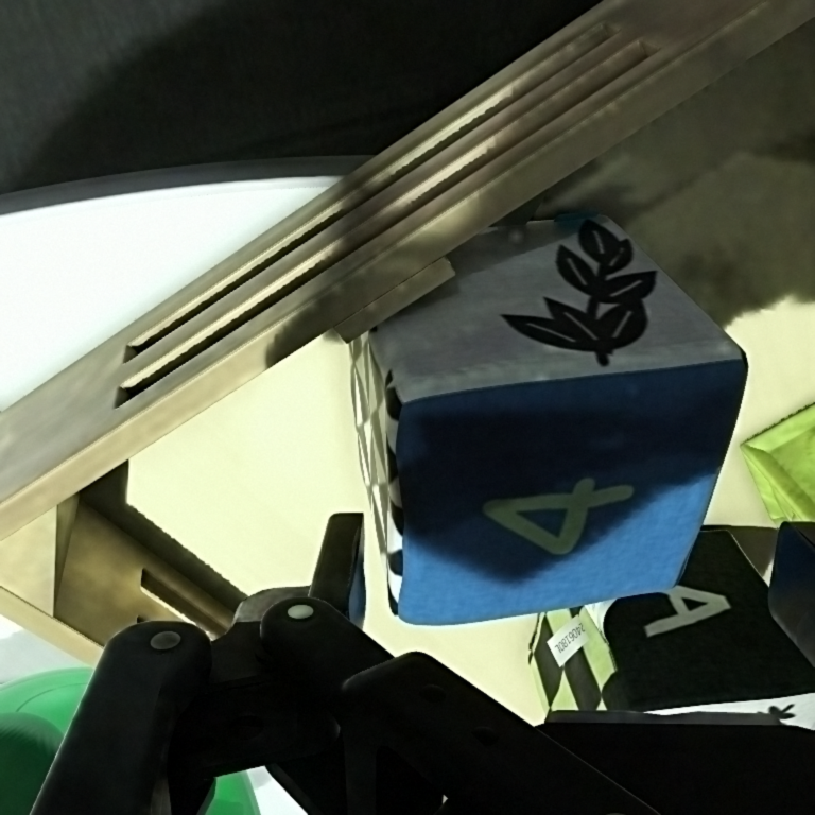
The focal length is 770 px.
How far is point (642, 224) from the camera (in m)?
0.231
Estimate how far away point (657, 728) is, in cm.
9.5
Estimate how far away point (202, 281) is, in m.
0.213
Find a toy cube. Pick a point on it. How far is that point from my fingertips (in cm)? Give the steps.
Where the fingertips would meet: pixel (554, 528), depth ≈ 17.3 cm
Toy cube: pixel (559, 395), depth ≈ 15.9 cm
Forward = object depth − fingertip depth = 15.9 − 17.3 = -1.4 cm
Right of the fingertips ≈ -0.2 cm
Down from the fingertips ≈ -3.0 cm
Total distance = √(forward² + right² + down²) = √((-1.4)² + (-0.2)² + (-3.0)²) = 3.3 cm
